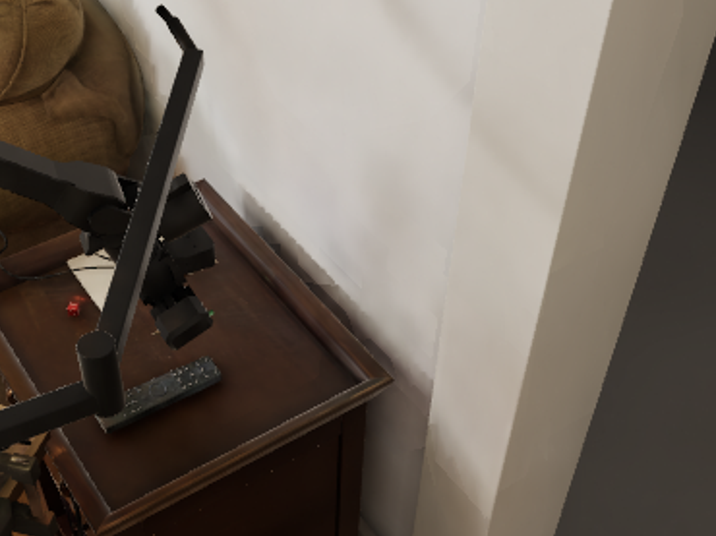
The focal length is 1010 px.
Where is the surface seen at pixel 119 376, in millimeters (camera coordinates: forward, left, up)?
(671, 161, -73)

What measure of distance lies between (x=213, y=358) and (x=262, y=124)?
35.5cm

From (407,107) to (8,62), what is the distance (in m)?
0.80

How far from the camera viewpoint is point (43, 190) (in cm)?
106.6

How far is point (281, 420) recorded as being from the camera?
51.16 inches

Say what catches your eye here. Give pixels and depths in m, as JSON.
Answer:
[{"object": "black remote control", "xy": [153, 391], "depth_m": 1.303}]

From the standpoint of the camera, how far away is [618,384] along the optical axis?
2237mm

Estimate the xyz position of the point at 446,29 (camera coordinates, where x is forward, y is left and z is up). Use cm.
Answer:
(103.7, -8.8, 23.9)

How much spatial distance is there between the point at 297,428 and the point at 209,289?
30.6 cm

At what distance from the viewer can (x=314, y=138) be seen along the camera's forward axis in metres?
1.36

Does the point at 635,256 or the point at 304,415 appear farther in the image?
the point at 304,415

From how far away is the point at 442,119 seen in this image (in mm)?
1102

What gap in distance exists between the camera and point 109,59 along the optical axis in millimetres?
1732

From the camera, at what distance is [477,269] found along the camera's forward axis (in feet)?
3.66

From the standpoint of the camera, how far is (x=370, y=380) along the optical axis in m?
1.33

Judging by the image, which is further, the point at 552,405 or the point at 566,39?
the point at 552,405

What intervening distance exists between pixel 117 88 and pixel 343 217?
591 millimetres
